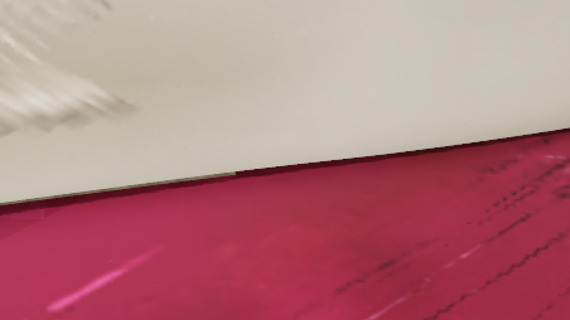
From this vantage point, how far off is point (216, 6) (centimetres)?
Somewhere near 23.5 centimeters.
From this vantage point, how far off is point (493, 101) (centimetres)?
Somewhere near 26.2 centimeters.
From this vantage point, how far off is point (75, 25) (centimetres)?
Somewhere near 22.8 centimeters.
